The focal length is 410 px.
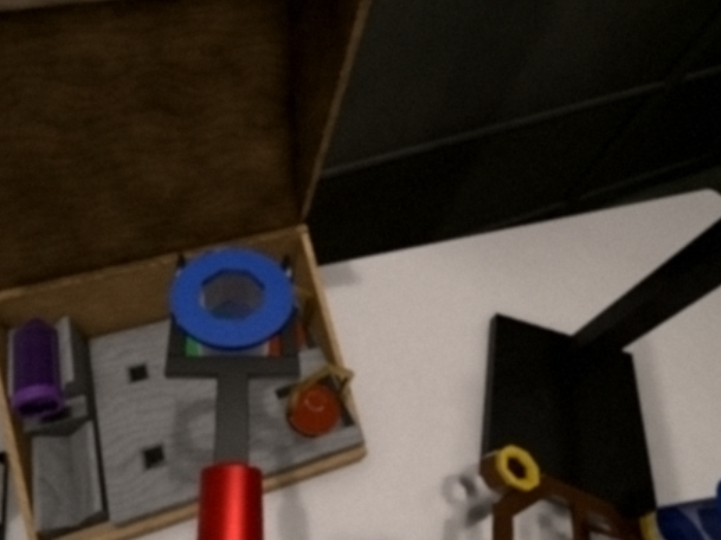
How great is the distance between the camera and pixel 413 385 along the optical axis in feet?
1.204

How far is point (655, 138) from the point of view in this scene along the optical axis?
164.7cm

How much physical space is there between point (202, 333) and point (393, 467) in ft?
0.790

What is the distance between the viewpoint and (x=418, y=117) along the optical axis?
3.031ft

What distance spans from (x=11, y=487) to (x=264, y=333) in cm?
26.6

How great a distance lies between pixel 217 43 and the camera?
224 millimetres

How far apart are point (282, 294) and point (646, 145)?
69.56 inches

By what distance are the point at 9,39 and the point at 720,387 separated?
57.5 cm

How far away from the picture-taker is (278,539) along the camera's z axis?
0.258 meters

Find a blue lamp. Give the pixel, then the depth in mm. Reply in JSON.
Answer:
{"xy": [247, 296], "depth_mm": 158}

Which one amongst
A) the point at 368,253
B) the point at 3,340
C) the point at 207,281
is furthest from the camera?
the point at 368,253

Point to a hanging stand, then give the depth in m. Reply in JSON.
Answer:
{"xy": [566, 381], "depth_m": 0.394}

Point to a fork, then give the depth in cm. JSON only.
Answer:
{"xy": [225, 511], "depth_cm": 9.1}

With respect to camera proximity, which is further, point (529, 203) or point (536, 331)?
point (529, 203)

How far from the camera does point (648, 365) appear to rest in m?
0.445

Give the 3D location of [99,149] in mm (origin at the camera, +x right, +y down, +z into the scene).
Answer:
(-152, -70, 207)

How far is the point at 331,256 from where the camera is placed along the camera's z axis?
1116mm

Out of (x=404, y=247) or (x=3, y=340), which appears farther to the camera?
(x=404, y=247)

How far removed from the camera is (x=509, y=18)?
87.3cm

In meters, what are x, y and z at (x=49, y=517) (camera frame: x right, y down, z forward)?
(-0.188, 0.150, 0.190)
